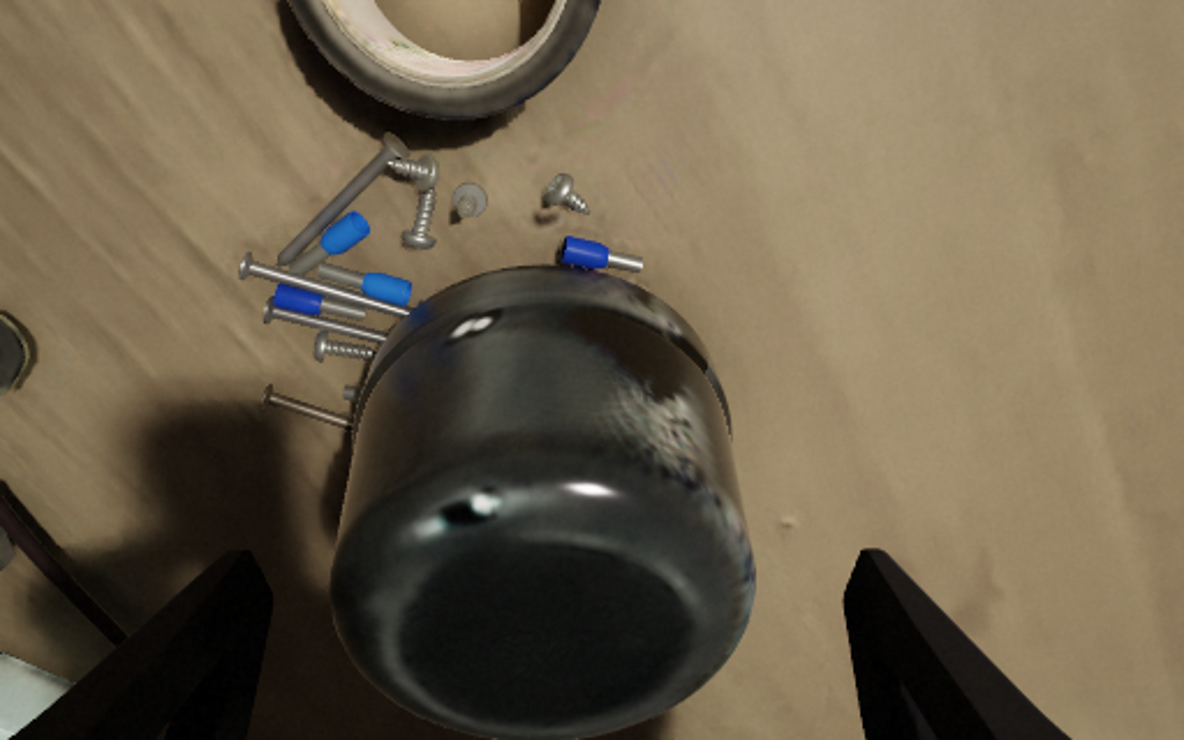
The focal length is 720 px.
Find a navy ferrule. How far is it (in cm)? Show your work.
Position in the image: (313, 301)
Edges: (275, 295), (364, 317)
Size in the image = √((364 - 275)² + (317 - 295)²) = 92 px
Real size ≈ 1.6 cm
Distance from the camera = focal length · real size / size in the image = 720 · 1.6 / 92 = 12.5 cm
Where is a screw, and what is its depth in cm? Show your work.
Position in the image: (364, 352)
Edges: (314, 346), (372, 346)
Size in the image = 372 - 314 = 58 px
Real size ≈ 1.1 cm
Distance from the camera = focal length · real size / size in the image = 720 · 1.1 / 58 = 13.7 cm
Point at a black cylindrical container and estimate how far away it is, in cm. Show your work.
Position in the image: (505, 426)
Edges: (345, 501), (742, 501)
Size in the image = 742 - 345 = 397 px
Real size ≈ 5.7 cm
Distance from the camera = focal length · real size / size in the image = 720 · 5.7 / 397 = 10.3 cm
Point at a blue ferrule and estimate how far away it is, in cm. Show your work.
Position in the image: (329, 271)
Edges: (319, 269), (411, 295)
Size in the image = √((411 - 319)² + (295 - 269)²) = 96 px
Real size ≈ 1.7 cm
Distance from the camera = focal length · real size / size in the image = 720 · 1.7 / 96 = 12.8 cm
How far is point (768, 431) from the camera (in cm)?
15.5
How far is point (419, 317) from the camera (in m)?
0.13
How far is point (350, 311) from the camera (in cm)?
13.6
